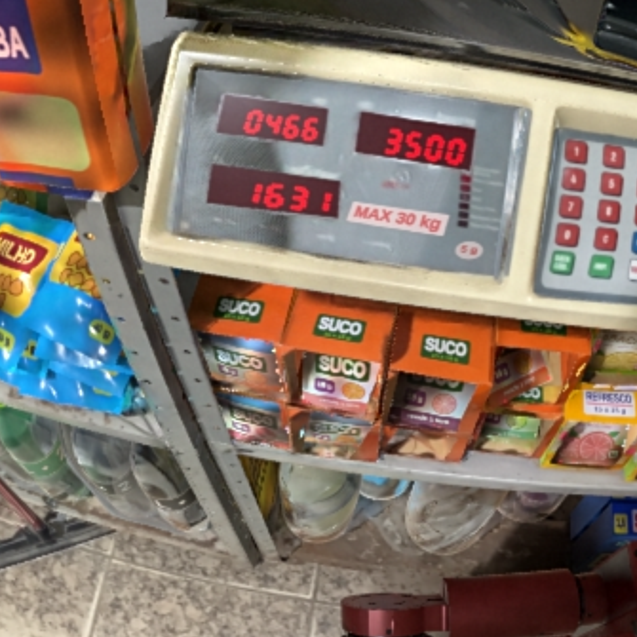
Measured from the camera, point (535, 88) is 33.5 centimetres away.
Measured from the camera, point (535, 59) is 34.3 centimetres away.
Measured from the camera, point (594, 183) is 34.7 centimetres away.
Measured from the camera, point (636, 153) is 34.1 centimetres away.
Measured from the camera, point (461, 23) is 36.1 centimetres away.
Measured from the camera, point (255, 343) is 59.7 centimetres away.
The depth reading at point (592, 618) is 39.0 centimetres.
